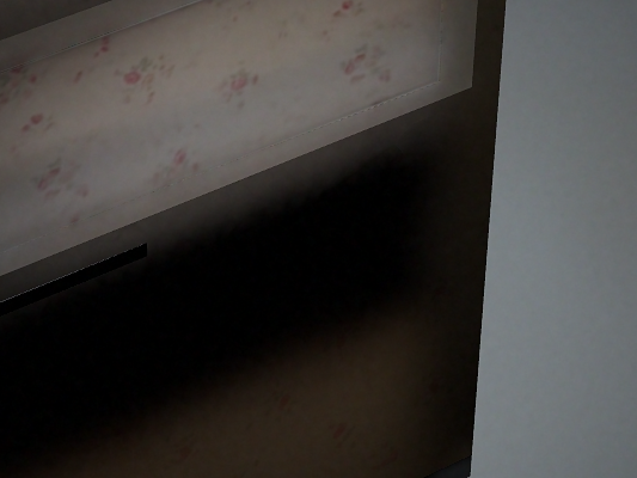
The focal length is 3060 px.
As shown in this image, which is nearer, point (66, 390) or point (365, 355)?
point (66, 390)

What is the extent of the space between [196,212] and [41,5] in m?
0.511

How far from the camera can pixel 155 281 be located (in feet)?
14.602

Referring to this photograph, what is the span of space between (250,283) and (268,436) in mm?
329

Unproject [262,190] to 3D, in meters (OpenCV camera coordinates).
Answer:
(-0.082, -0.071, 4.482)

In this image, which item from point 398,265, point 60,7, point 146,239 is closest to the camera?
point 60,7

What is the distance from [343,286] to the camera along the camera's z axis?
4.709 m

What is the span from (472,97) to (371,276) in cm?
32.5

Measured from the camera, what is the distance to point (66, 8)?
159.88 inches

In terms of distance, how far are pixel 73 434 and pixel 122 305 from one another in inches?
8.86

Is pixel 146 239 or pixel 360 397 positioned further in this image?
pixel 360 397

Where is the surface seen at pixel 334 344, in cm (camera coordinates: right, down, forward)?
(2.4, 16.5, 477.2)

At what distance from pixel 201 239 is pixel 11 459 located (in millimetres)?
424

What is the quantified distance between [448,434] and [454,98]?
0.699 meters

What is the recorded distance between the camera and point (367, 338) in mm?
4813

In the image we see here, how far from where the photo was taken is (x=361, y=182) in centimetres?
460.4

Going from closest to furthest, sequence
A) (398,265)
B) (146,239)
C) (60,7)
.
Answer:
(60,7) → (146,239) → (398,265)

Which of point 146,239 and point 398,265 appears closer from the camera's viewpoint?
point 146,239

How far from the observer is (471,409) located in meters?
5.077

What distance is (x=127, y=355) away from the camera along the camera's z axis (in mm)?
4500

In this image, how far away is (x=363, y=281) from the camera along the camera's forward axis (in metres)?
4.732

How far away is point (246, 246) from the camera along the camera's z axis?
4528 millimetres

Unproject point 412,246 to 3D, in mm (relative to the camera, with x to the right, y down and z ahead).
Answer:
(147, 12, 4758)
